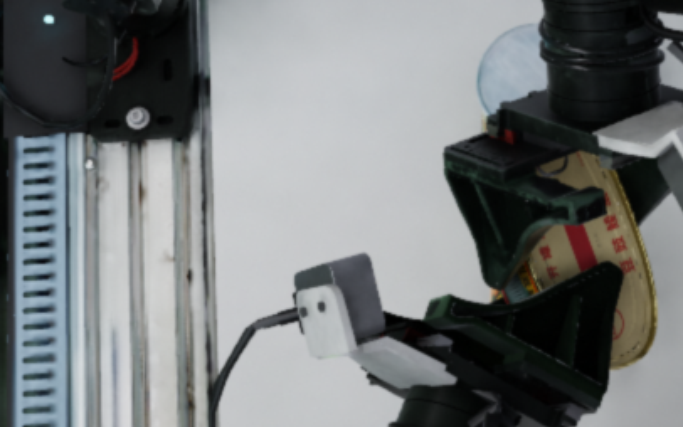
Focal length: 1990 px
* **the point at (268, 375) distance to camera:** 1.3 metres
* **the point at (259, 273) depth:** 1.3 metres
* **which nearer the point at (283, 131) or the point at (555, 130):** The point at (555, 130)
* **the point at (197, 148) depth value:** 1.3 metres
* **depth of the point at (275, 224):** 1.3 metres
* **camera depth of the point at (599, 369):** 1.0 metres
